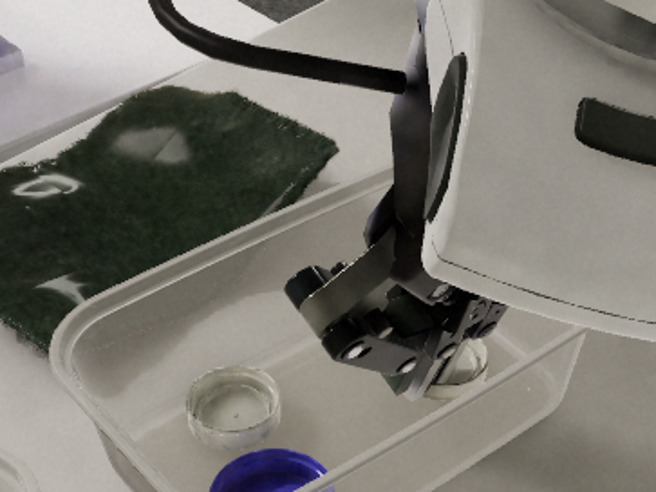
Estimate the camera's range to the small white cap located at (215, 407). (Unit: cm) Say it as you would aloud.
Forty-six centimetres.
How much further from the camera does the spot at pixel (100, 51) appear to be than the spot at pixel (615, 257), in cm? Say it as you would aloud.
Seventy-one centimetres.
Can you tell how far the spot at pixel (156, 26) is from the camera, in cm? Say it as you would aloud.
Ninety-eight centimetres.
